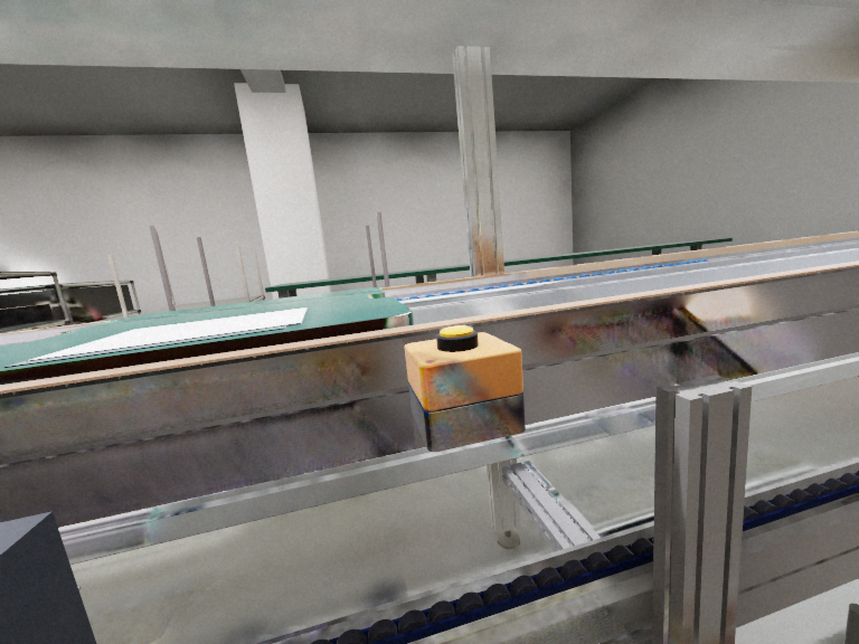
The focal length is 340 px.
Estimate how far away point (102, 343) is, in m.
0.33
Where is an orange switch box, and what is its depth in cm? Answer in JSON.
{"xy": [443, 380], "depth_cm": 21.9}
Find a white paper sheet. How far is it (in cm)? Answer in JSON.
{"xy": [101, 344], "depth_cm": 32.4}
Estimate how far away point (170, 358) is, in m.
0.28
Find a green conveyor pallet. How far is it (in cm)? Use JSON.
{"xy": [370, 319], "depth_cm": 31.9}
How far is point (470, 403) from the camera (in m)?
0.23
